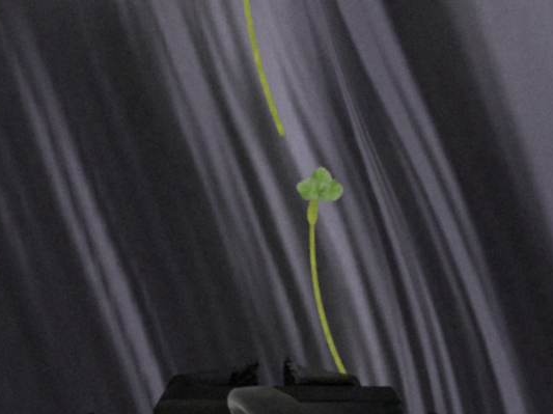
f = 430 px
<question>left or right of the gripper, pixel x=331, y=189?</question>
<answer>right</answer>
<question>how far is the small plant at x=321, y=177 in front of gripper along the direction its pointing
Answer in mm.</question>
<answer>82 millimeters</answer>
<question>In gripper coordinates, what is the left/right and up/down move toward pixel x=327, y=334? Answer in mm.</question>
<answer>right: 36 millimeters and down: 15 millimeters</answer>
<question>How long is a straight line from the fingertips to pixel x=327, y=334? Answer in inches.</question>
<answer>4.1 inches</answer>
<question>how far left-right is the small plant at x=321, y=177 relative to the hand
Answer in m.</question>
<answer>right: 0.030 meters</answer>
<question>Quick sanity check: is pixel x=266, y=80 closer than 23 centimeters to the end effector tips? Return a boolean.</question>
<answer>true</answer>
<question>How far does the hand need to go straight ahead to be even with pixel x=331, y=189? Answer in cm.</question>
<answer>8.4 centimeters</answer>
